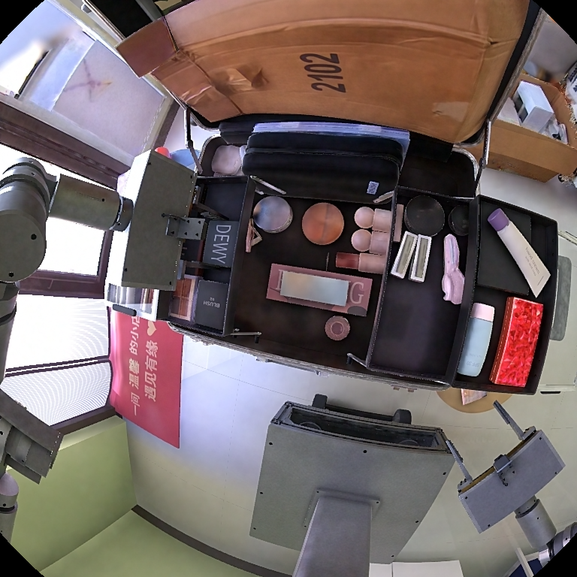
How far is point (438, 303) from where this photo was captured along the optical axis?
335 millimetres

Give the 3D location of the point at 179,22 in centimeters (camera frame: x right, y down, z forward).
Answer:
(-13.6, -33.5, 18.2)

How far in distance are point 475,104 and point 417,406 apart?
3.353ft

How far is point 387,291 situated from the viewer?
35.6 centimetres

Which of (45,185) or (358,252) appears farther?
(358,252)

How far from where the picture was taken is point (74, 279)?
3.424 ft

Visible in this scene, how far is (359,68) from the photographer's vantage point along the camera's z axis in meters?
0.23

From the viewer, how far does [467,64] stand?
0.15 m

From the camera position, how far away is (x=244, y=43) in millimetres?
215

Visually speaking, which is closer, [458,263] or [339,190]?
[458,263]

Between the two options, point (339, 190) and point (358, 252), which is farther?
point (358, 252)

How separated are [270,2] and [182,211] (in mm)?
278

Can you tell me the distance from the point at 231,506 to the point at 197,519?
39.2 cm

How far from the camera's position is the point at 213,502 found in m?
1.11

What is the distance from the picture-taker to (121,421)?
1.27 metres

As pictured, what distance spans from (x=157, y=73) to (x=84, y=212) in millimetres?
266

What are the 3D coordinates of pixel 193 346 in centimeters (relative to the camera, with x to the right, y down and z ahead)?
(-44.9, 27.5, 115.4)
